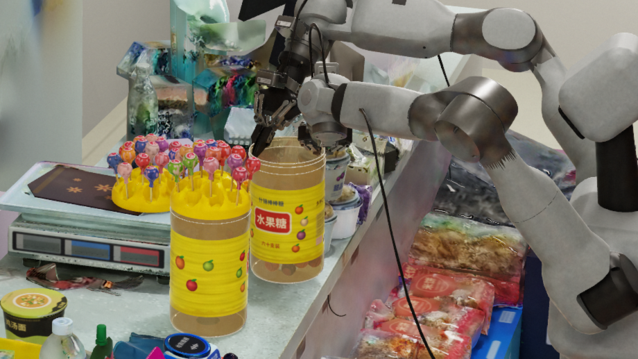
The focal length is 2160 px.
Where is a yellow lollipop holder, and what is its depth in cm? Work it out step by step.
Position in the image: (136, 196)
Endpoints: (136, 211), (146, 135)
Span in the image = sqrt((146 - 136)^2 + (211 - 135)^2) = 77 px
Real span: about 14.2 cm
Distance from the camera = focal length * real span / span in the image = 2160 * 14.2 / 77 = 398.3 cm
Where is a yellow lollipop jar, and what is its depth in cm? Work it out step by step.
Position in the image: (215, 287)
Endpoints: (169, 271), (248, 273)
Span in the image = sqrt((248 - 169)^2 + (273 - 271)^2) = 79 px
Real span: about 13.1 cm
Distance from the camera = focal length * real span / span in the image = 2160 * 13.1 / 79 = 358.2 cm
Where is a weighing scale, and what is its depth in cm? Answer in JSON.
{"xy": [31, 203], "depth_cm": 385.1}
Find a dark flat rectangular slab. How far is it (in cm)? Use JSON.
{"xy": [91, 192], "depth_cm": 390.7}
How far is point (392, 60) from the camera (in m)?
4.747
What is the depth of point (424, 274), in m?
4.561
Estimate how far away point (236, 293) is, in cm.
361.6
